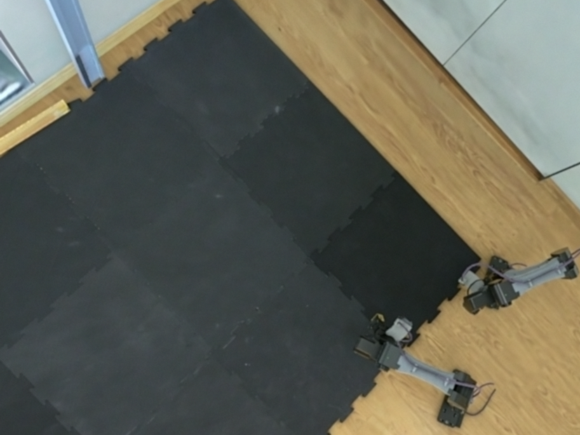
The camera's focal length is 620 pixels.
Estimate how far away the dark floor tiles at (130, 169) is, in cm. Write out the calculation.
Physical span ≈ 49.8 cm
Edge pixels: (71, 101), (163, 207)
Span in the image = √((163 − 71)² + (207 − 101)²) = 140 px
Distance from the camera = focal length × physical span ÷ span in the image = 620 × 49.8 ÷ 140 = 220.5 cm
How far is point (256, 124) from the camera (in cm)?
232.8
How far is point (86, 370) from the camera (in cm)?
204.2
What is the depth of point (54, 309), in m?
2.059
